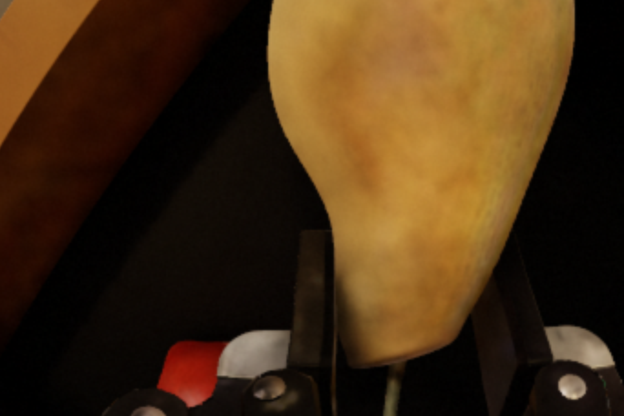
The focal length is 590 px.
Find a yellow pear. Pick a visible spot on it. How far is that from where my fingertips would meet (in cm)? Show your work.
Where the fingertips would meet: pixel (404, 267), depth ~ 12.5 cm
Yellow pear: pixel (480, 53), depth ~ 8.8 cm
Ahead = object depth - fingertip depth = 8.8 - 12.5 = -3.7 cm
Right of the fingertips ~ 0.9 cm
Down from the fingertips ~ -3.7 cm
Total distance = sqrt(ahead**2 + right**2 + down**2) = sqrt((-3.7)**2 + 0.9**2 + (-3.7)**2) = 5.3 cm
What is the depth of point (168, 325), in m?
0.191
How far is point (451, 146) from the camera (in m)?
0.092
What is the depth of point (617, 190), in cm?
18.4
